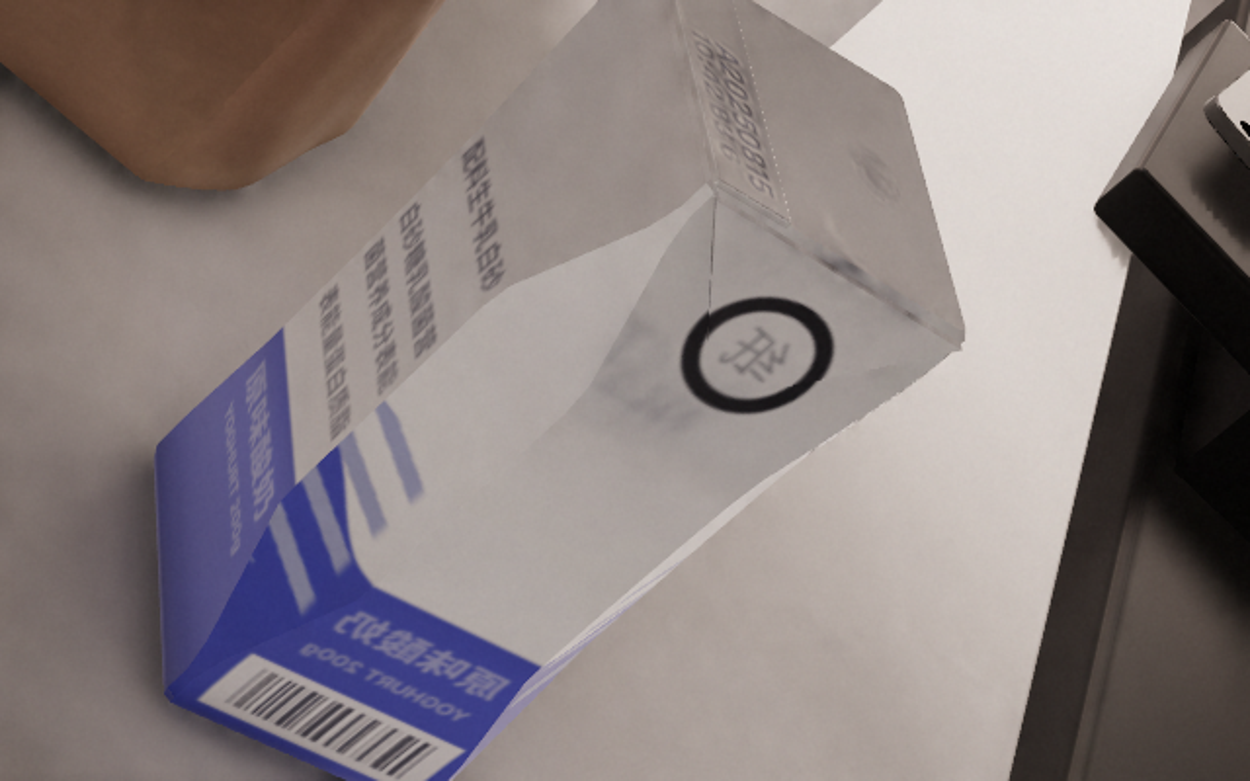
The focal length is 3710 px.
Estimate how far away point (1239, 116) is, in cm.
75.8
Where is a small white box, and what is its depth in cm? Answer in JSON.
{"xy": [694, 168], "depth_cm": 40.6}
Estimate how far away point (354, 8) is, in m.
0.508
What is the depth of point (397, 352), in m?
0.432
